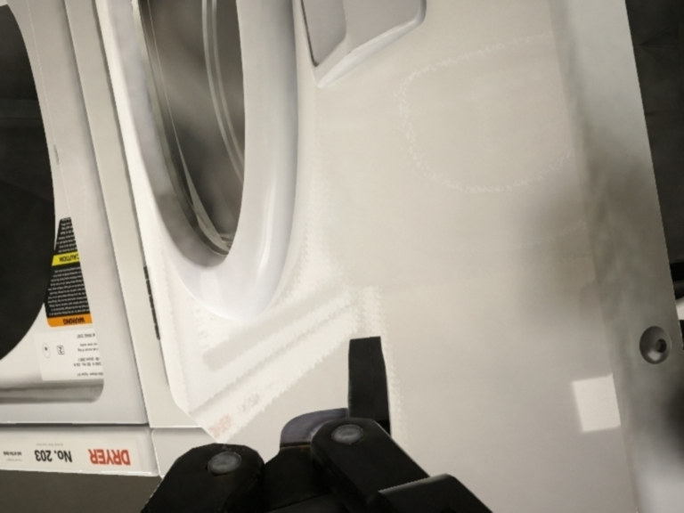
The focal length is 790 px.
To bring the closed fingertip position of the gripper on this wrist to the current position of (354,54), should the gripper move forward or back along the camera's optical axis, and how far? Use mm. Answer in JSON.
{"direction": "forward", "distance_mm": 26}

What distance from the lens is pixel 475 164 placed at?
0.166 meters

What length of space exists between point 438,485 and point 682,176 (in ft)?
3.407

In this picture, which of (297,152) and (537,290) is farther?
(297,152)

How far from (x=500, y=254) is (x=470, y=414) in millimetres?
46

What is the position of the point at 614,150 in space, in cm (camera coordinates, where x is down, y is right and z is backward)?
(-1.8, 4.6, -13.5)

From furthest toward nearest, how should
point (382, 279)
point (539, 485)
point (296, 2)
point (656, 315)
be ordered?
1. point (296, 2)
2. point (382, 279)
3. point (539, 485)
4. point (656, 315)

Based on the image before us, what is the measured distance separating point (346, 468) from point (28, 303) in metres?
1.304

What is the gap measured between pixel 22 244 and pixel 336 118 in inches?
49.93

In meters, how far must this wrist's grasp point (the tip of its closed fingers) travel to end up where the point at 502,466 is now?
0.026

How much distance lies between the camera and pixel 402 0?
176 mm

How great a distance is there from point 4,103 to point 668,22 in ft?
3.418

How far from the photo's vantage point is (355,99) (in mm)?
215

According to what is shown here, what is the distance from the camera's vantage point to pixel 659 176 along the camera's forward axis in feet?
3.444

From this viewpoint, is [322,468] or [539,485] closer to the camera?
[322,468]

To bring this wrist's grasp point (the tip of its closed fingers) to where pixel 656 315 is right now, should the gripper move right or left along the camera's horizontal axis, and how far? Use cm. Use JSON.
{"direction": "right", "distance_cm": 1.9}

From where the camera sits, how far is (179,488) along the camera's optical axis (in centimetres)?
11.0

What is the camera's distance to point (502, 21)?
0.148 m

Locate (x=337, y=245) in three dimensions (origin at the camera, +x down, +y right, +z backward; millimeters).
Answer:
(-4, -2, -249)

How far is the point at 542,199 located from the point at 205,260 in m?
0.307

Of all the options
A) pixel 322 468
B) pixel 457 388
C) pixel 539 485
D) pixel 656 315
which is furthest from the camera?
pixel 457 388

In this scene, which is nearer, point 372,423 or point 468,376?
point 372,423

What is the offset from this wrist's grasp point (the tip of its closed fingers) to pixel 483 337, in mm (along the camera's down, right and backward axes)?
(-5, -5, -6)

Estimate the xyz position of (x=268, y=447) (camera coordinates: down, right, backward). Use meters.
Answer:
(0.093, -0.036, -0.387)

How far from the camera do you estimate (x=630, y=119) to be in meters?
0.137

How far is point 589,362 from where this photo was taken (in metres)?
0.144

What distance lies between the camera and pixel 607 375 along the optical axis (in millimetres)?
140
